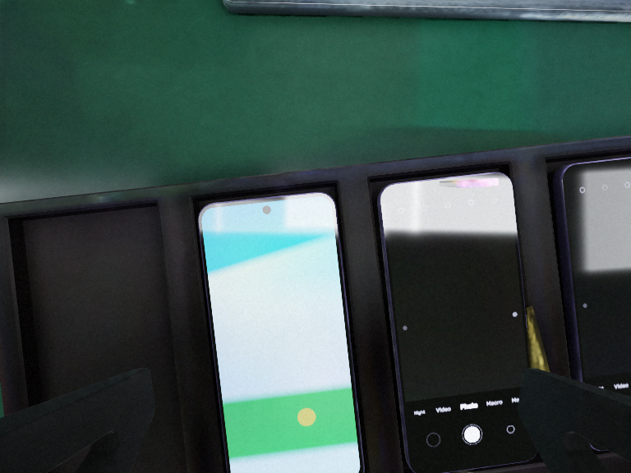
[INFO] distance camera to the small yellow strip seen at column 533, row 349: 0.169 m
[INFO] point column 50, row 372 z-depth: 0.172 m
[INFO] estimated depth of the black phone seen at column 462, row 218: 0.167 m
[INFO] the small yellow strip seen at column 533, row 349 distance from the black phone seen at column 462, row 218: 0.083 m
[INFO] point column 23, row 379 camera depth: 0.163 m
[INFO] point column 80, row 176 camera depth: 0.184 m
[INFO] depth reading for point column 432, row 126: 0.190 m
